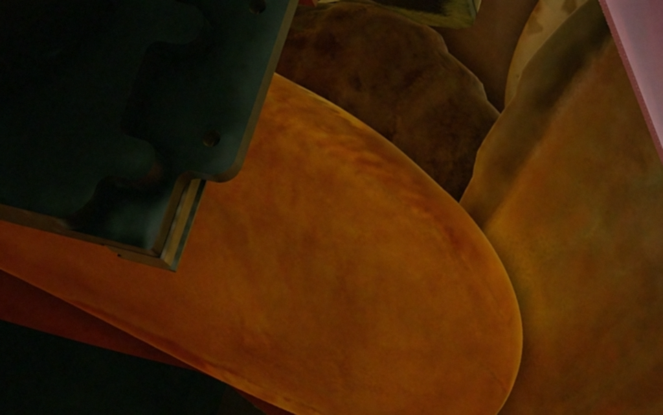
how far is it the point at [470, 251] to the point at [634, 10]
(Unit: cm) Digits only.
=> 17.7
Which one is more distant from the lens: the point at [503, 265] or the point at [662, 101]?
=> point at [503, 265]
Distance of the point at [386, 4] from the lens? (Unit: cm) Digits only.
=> 32.5
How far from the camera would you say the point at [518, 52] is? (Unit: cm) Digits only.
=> 36.4
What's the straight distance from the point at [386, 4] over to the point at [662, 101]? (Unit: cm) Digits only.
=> 19.6
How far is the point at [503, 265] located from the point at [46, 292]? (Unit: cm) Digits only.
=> 9.9
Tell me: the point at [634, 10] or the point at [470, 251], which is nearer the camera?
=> point at [634, 10]
